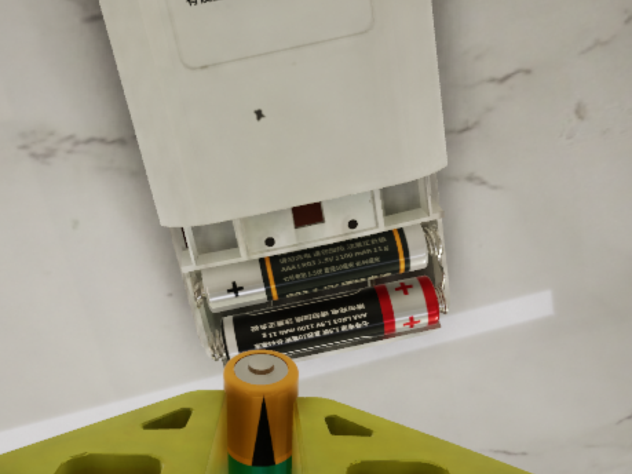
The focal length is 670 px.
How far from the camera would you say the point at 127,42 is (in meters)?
0.108

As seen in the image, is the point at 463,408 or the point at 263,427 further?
the point at 463,408

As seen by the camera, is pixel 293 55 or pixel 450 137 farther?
pixel 450 137

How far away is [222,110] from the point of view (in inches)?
4.40

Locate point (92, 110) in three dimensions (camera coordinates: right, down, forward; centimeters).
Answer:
(-4.3, -2.4, 12.7)

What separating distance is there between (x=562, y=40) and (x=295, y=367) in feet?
0.287

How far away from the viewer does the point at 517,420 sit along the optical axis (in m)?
0.165

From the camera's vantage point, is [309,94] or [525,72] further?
[525,72]

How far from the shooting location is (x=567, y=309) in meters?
0.156

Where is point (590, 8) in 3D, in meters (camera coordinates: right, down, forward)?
(0.052, -0.044, 0.134)

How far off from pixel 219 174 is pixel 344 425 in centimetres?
5.1

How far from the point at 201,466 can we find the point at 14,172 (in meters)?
0.086

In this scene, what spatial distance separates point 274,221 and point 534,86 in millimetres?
59

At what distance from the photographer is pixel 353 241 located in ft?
0.424

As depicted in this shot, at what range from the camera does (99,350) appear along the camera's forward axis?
144 mm

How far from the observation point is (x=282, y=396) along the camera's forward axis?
0.283ft

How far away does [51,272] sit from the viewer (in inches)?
5.38
